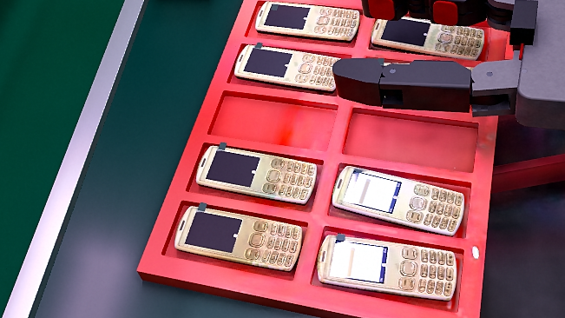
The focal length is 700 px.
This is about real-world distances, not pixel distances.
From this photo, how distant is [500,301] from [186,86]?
92.4 centimetres

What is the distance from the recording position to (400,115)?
2.709 feet

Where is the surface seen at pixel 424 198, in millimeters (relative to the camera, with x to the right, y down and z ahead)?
(149, 41, 751)

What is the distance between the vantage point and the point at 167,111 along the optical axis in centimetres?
88.7

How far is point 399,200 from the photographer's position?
0.752m

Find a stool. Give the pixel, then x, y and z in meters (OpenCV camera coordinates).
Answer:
(518,175), at (0.507, 0.036, 1.545)

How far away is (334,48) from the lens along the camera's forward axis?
0.890 meters

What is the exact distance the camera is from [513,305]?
1502 mm

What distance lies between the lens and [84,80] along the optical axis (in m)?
0.939

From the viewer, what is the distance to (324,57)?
87.9cm

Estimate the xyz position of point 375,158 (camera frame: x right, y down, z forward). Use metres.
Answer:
(0.105, -0.001, 0.802)

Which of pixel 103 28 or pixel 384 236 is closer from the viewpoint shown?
pixel 384 236

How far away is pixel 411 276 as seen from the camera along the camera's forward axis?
70.2cm

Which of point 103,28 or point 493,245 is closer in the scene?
point 103,28

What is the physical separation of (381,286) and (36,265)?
0.374 meters

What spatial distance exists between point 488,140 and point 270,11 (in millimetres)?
334

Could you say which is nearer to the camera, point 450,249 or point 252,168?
point 450,249

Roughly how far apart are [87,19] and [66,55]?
0.072m
